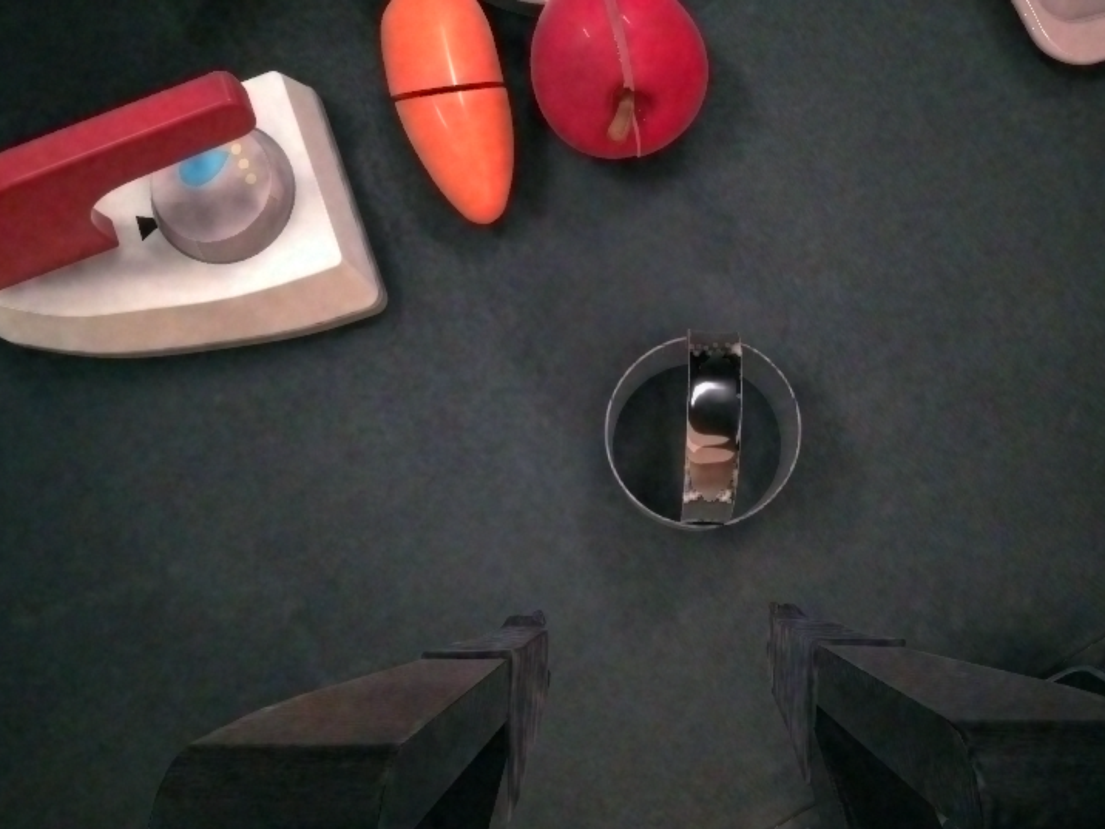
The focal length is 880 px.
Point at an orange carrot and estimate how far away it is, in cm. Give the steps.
Pixel: (463, 64)
Edges: (401, 121), (507, 95)
Apparent size = √((507 − 401)² + (121 − 95)²) = 109 px
Actual size ≈ 3.3 cm
Depth = focal length × actual size ÷ apparent size = 880 × 3.3 ÷ 109 = 26.6 cm
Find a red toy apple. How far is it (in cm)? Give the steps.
Pixel: (613, 59)
Edges: (532, 79), (708, 79)
Apparent size = 708 − 532 = 176 px
Actual size ≈ 5.1 cm
Depth = focal length × actual size ÷ apparent size = 880 × 5.1 ÷ 176 = 25.5 cm
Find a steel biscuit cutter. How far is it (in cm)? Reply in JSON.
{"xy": [723, 380], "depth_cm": 20.9}
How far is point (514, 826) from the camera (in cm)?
27.6
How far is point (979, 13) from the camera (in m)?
0.29
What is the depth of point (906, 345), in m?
0.28
